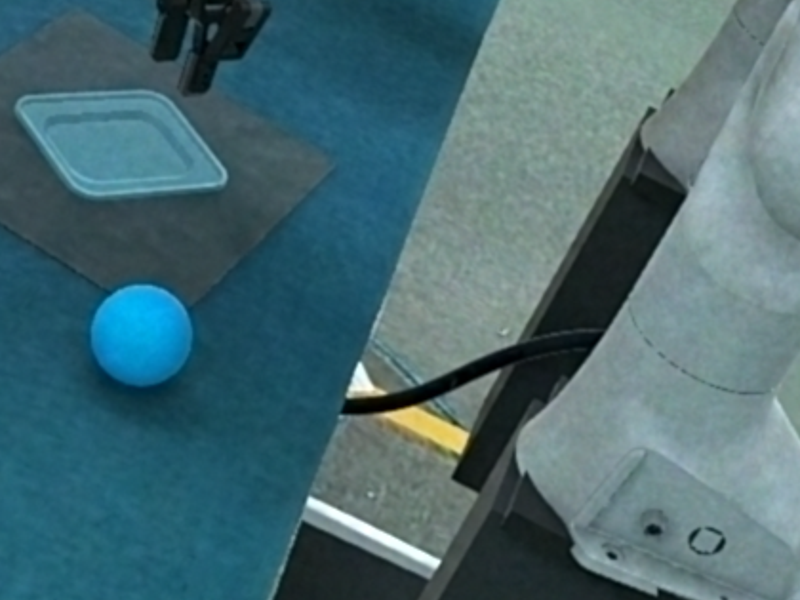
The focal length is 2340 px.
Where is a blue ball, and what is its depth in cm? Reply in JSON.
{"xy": [141, 320], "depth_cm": 147.2}
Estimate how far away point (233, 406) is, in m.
1.529
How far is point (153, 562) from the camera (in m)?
1.385
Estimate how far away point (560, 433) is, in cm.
153.9
